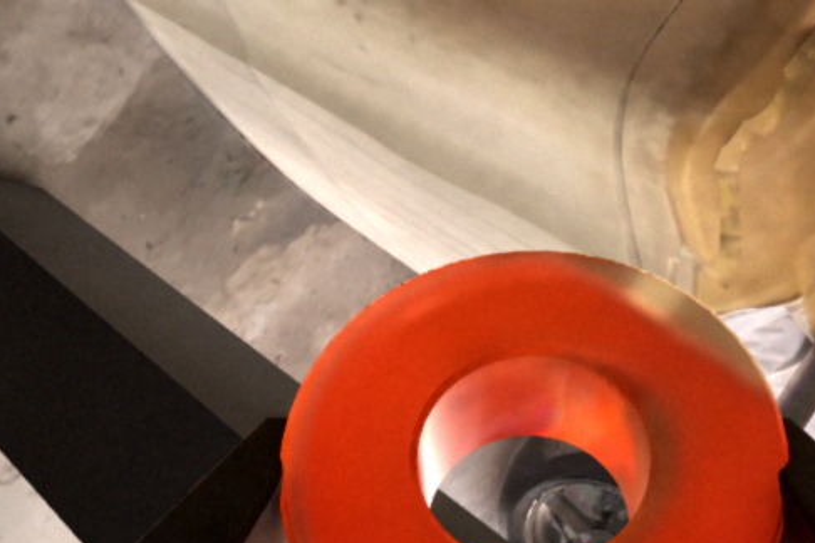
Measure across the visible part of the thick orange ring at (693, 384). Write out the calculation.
Actual span ≈ 5.2 cm
Opposite edges: (286, 426), (782, 426)
Apparent span = 782 − 286 = 496 px
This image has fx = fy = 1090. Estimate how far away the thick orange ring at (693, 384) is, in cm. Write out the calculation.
Distance = focal length × actual span ÷ apparent span = 1090 × 5.2 ÷ 496 = 11.4 cm
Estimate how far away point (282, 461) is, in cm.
11.3
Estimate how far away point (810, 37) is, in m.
0.53
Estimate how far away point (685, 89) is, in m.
0.54
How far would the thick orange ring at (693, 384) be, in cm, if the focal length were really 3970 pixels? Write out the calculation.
Distance = focal length × actual span ÷ apparent span = 3970 × 5.2 ÷ 496 = 41.6 cm
